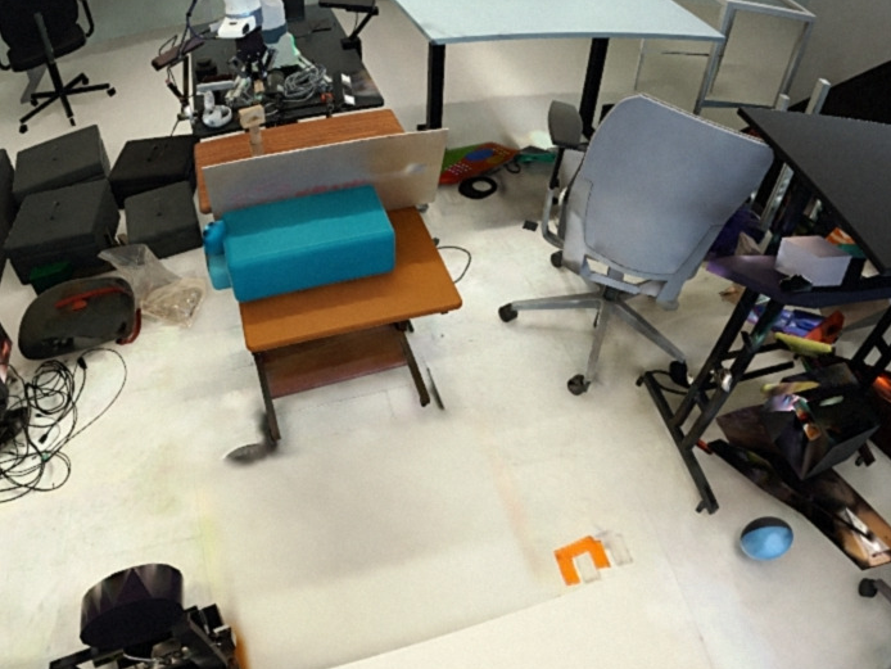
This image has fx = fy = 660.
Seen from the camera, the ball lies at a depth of 1.69 meters.
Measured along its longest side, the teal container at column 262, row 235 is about 0.46 meters.
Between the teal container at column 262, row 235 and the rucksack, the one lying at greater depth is the rucksack.
